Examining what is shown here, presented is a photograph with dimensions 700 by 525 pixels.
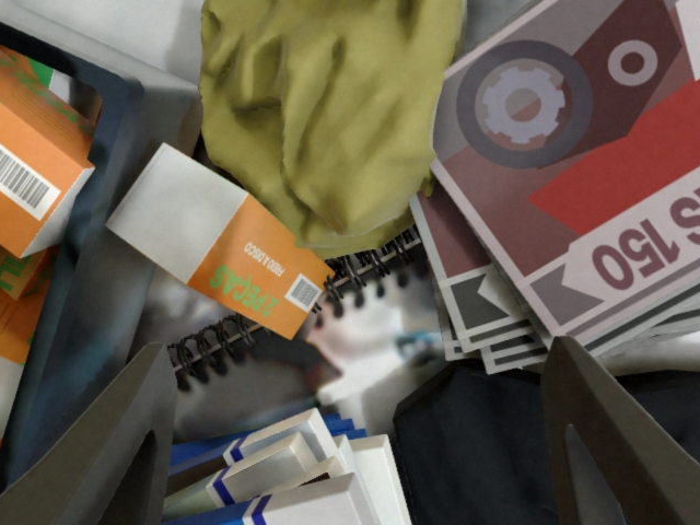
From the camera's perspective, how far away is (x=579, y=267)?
247 millimetres

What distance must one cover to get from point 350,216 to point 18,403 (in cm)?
16.4

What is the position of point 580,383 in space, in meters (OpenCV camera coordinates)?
(0.036, 0.019, 0.101)

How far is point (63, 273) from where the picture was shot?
25.6 centimetres

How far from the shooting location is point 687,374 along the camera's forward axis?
301 mm

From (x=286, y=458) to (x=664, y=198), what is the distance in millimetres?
168

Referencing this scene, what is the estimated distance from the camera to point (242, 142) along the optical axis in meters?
0.285

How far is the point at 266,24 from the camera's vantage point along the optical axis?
0.286m

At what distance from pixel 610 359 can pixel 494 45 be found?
0.186 m

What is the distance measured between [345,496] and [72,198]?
0.148 metres

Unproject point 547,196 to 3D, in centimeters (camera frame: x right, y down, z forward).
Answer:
(7.5, -2.5, 24.6)

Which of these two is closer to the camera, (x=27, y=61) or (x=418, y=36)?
(x=418, y=36)

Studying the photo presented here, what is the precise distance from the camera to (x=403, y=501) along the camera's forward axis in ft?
0.916

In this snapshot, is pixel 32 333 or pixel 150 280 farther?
pixel 150 280

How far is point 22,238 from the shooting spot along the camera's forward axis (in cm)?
24.1

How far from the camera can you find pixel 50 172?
0.769ft

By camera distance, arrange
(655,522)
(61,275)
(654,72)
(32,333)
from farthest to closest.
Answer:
(32,333), (61,275), (654,72), (655,522)

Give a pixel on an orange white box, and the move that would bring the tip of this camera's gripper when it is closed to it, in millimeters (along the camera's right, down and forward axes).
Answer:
[202, 244], offset (-58, -25, 129)
